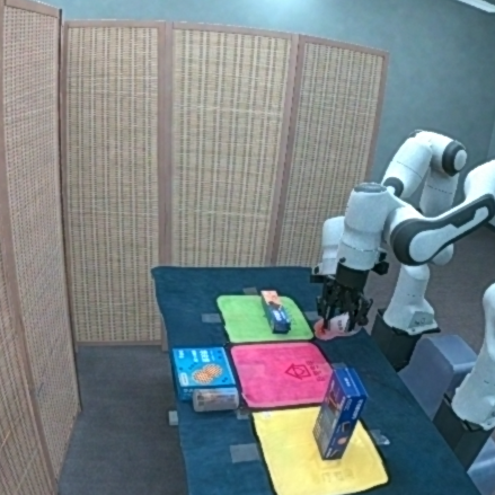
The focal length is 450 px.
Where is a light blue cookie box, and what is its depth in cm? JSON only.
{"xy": [197, 370], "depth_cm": 119.6}
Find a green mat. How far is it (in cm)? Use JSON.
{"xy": [247, 316], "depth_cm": 155.3}
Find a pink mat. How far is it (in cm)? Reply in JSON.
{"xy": [292, 369], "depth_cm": 129.9}
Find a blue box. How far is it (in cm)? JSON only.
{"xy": [338, 424], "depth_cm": 92.3}
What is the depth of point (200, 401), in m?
1.090
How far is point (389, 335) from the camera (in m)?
1.532
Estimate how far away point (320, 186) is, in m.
2.099
